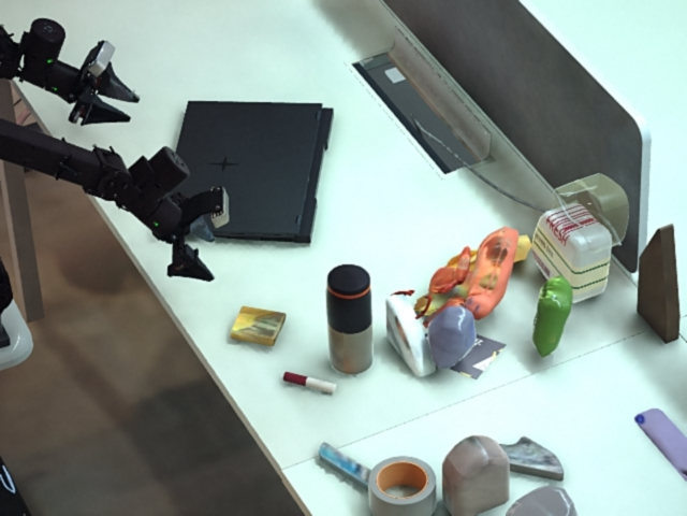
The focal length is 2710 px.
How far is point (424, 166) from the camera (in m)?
4.710
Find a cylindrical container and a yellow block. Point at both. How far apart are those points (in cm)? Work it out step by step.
Cylindrical container: at (352, 356), depth: about 428.6 cm
Yellow block: at (259, 319), depth: about 438.7 cm
Difference in the image plane: about 16.1 cm
Depth difference = 438.7 - 428.6 = 10.1 cm
Total distance = sqrt(difference in the image plane^2 + depth difference^2) = sqrt(16.1^2 + 10.1^2) = 19.0 cm
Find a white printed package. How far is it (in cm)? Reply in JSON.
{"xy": [573, 218], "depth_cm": 433.6}
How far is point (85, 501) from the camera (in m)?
5.165
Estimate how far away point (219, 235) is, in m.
4.565
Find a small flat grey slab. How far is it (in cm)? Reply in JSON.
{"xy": [547, 464], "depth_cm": 412.2}
